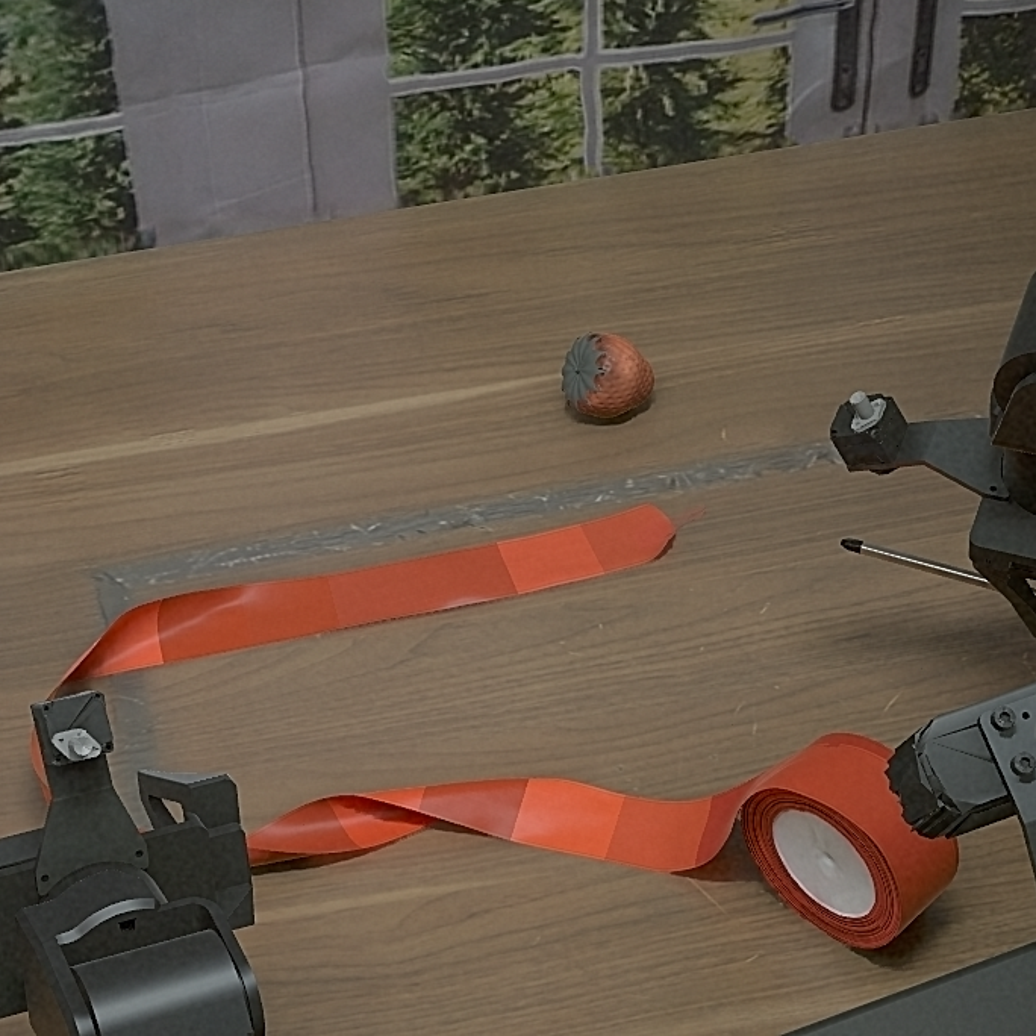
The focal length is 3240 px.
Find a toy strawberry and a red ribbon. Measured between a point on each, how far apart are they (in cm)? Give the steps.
Toy strawberry: pixel (612, 370), depth ~ 172.2 cm
Red ribbon: pixel (865, 883), depth ~ 143.9 cm
Offset across the image ~ 25.2 cm
Depth offset = 172.2 - 143.9 = 28.3 cm
Total distance = sqrt(offset across the image**2 + depth offset**2) = sqrt(25.2**2 + 28.3**2) = 37.9 cm
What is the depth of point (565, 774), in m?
1.562
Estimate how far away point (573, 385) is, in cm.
173.8
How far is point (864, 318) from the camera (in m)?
1.799
